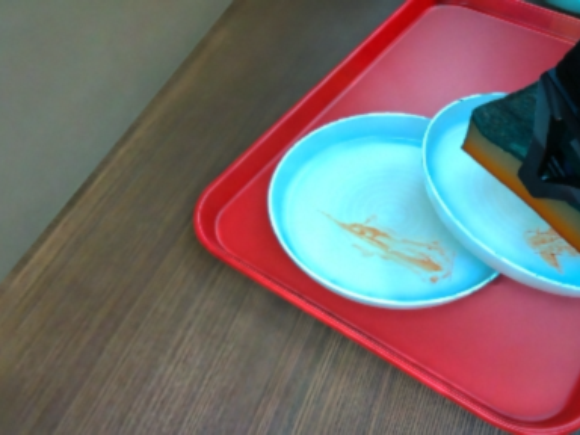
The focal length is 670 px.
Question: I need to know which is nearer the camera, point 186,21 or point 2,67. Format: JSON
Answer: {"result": "point 2,67"}

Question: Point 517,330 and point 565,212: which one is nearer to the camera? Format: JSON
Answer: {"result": "point 565,212"}

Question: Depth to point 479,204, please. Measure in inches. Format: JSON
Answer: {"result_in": 18.5}

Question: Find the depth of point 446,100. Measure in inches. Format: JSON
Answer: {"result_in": 23.4}

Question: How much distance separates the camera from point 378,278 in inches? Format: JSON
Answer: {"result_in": 18.5}

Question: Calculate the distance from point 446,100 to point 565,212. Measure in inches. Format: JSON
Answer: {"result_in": 11.8}

